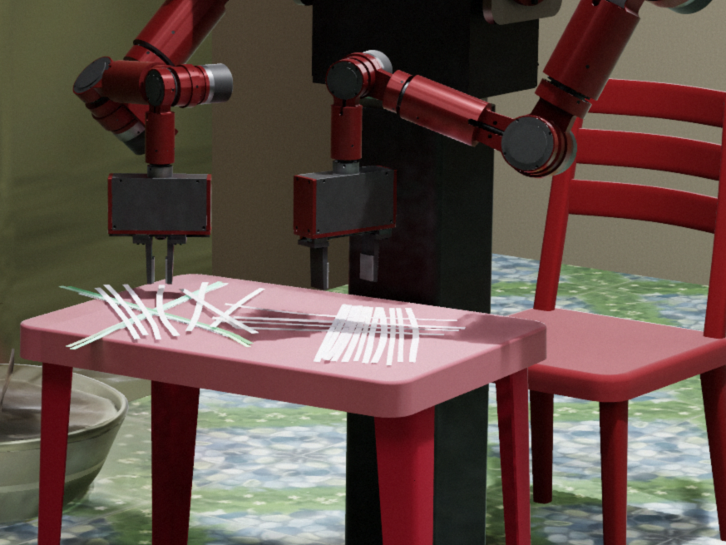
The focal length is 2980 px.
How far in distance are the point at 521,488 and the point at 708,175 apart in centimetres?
87.5

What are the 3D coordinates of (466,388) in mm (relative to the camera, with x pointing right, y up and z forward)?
(141, -158, 4029)

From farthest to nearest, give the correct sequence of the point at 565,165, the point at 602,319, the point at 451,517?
1. the point at 602,319
2. the point at 451,517
3. the point at 565,165

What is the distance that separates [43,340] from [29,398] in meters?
1.117

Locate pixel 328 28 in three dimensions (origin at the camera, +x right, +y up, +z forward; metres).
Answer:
(-0.050, 0.360, 4.394)

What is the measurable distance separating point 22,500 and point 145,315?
820 mm

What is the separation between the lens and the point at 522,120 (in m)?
4.064

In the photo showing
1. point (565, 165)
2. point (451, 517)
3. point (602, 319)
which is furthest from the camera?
point (602, 319)

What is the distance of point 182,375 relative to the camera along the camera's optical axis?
13.279ft

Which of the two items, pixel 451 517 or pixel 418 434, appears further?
pixel 451 517

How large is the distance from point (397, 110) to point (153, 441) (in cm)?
72.2

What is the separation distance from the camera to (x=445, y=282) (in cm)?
438.5

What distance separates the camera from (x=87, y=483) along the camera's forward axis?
5.063 metres

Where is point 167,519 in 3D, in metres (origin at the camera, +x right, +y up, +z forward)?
(-0.301, -0.381, 4.589)

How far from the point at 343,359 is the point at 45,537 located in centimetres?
58.8

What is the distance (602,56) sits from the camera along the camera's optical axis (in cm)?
406.8

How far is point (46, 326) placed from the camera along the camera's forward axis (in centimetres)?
417.7

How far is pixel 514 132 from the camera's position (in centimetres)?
406.5

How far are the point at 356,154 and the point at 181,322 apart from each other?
354 millimetres

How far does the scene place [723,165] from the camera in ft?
15.840

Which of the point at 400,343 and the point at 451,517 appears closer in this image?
the point at 400,343

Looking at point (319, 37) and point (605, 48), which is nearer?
point (605, 48)

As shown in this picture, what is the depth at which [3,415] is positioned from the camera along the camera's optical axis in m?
5.108
